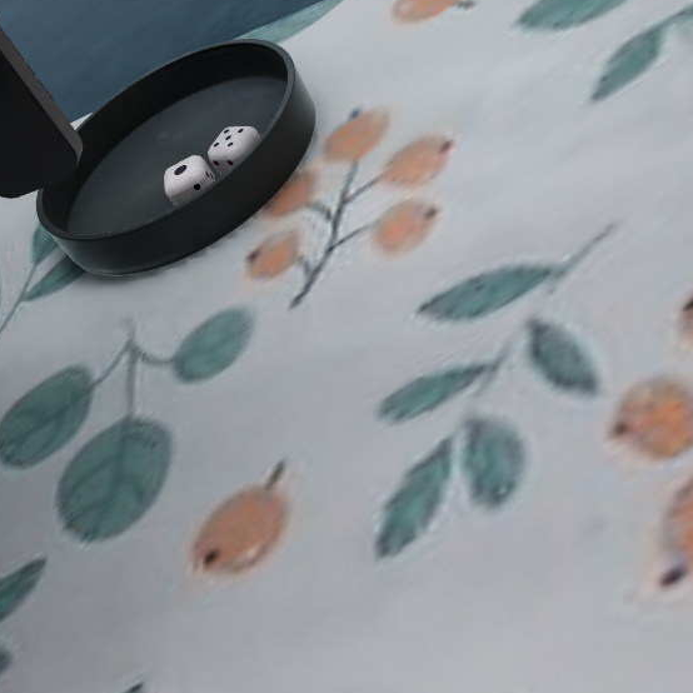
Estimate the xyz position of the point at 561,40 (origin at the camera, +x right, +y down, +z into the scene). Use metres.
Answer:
(0.055, -0.078, 0.357)

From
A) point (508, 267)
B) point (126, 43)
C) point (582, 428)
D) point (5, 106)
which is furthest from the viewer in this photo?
point (126, 43)

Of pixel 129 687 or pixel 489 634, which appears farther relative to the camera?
pixel 129 687

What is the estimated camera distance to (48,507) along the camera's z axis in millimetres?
320

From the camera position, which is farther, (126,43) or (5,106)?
(126,43)

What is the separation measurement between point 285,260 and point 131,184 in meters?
0.079

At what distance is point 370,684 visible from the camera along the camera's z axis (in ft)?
0.792

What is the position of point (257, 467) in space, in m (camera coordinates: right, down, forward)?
(-0.019, 0.026, 0.296)

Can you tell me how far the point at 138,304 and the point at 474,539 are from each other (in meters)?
0.142

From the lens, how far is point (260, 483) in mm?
292

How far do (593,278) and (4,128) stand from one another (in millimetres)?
125

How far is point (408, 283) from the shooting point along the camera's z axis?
1.037ft

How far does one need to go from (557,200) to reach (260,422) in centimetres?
8.3

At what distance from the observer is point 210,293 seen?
35.1 cm

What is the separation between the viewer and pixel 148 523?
0.300 meters

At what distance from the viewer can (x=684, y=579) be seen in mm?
227

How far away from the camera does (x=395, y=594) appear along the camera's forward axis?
9.97 inches

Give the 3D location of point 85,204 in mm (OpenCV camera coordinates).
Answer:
(-77, -42, 409)

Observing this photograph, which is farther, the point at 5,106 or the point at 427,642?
the point at 5,106

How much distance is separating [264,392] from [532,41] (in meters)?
0.123

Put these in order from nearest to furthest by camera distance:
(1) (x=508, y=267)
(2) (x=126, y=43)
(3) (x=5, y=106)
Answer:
(3) (x=5, y=106) → (1) (x=508, y=267) → (2) (x=126, y=43)

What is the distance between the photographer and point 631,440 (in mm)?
253
